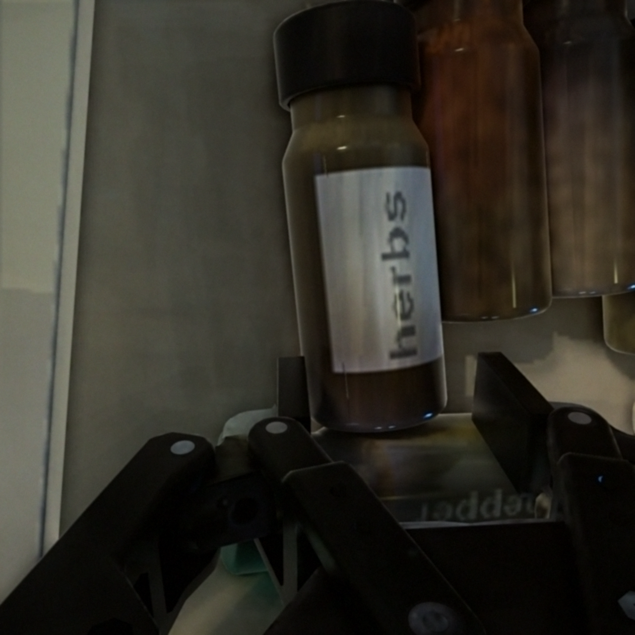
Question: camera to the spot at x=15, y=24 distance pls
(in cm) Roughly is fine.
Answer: 10 cm

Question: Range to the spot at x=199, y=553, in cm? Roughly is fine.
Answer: 12 cm

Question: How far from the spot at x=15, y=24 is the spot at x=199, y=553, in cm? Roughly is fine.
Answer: 10 cm

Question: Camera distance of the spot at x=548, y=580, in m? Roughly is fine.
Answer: 0.09 m

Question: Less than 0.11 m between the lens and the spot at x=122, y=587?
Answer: yes

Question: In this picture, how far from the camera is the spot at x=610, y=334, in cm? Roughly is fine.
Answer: 22 cm

